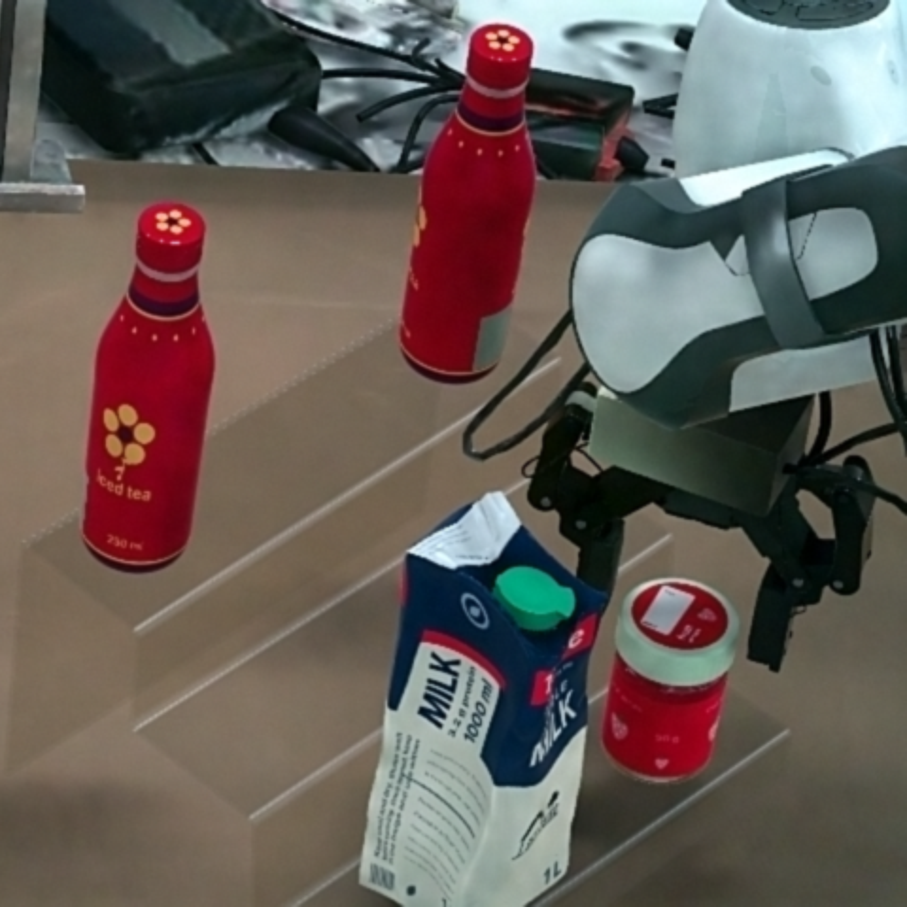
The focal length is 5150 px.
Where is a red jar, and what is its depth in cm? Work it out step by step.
Position in the image: (647, 737)
Opposite edges: (604, 710), (716, 732)
Span in pixels = √((716 − 604)² + (732 − 710)²) = 114 px
Real span ≈ 5.2 cm
Depth = focal length × real span / span in pixels = 5150 × 5.2 / 114 = 234.9 cm
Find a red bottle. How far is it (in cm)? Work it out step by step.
Position in the image: (163, 403)
Opposite edges: (90, 406), (205, 423)
Span in pixels = √((205 − 90)² + (423 − 406)²) = 116 px
Real span ≈ 5.0 cm
Depth = focal length × real span / span in pixels = 5150 × 5.0 / 116 = 222.0 cm
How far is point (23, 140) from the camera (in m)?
2.688
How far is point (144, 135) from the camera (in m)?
2.763
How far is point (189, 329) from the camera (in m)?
2.203
